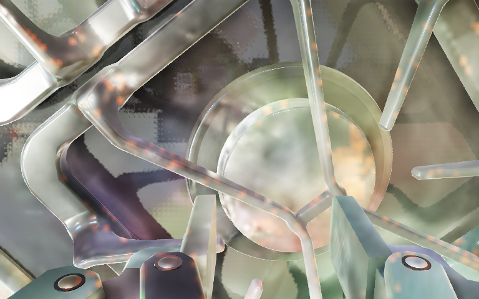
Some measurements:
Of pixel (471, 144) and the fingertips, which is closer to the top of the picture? pixel (471, 144)
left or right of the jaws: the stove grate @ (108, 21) left
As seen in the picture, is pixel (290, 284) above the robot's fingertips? no
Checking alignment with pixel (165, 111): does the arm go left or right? left
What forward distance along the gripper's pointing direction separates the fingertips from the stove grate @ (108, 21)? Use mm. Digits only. 84
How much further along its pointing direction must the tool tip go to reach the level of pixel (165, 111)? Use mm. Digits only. 115
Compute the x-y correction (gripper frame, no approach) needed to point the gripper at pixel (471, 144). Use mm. 134 to the right; 14 down
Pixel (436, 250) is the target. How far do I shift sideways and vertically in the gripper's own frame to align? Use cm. 9.1 to the right; 5.2 down
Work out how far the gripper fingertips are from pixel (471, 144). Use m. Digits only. 0.190
